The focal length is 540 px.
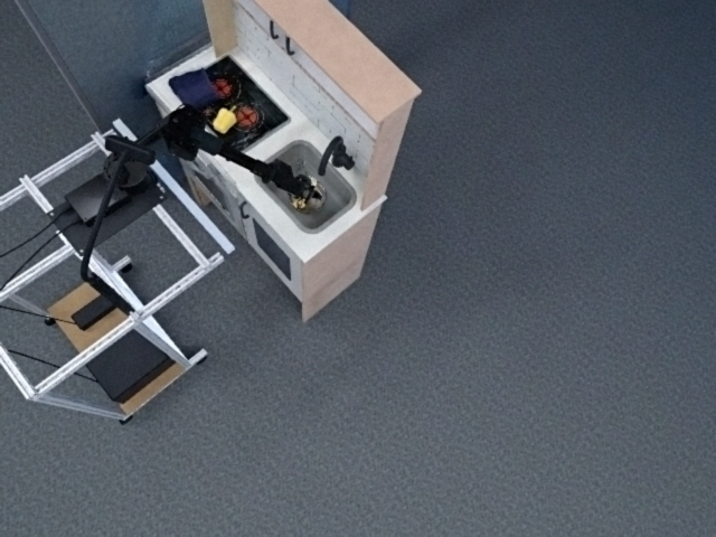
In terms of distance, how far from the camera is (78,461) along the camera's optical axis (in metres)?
1.738

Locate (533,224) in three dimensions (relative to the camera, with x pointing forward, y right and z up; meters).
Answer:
(2.188, 0.713, 0.180)

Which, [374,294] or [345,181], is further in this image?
[374,294]

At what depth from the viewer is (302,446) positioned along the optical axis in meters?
1.819

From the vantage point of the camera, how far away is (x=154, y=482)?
5.705 ft

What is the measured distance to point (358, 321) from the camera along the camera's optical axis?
6.504ft

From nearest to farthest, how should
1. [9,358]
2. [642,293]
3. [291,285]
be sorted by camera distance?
1. [9,358]
2. [291,285]
3. [642,293]

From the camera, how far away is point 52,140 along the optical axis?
82.92 inches

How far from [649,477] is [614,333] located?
1.688ft

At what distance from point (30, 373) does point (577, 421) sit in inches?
75.21

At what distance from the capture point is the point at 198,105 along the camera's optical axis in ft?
4.619

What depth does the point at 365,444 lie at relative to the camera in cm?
184.0

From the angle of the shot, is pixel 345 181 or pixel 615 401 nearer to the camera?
pixel 345 181

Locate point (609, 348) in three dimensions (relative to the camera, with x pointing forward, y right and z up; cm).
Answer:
(204.2, 95.4, -30.4)

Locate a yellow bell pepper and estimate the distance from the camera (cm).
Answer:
(224,118), 138.1 cm

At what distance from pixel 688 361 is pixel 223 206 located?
5.954 ft

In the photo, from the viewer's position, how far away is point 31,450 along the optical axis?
173.6cm

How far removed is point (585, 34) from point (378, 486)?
2.236 meters

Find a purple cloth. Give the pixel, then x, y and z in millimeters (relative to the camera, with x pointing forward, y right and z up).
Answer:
(198, 86), at (1432, -425, 484)
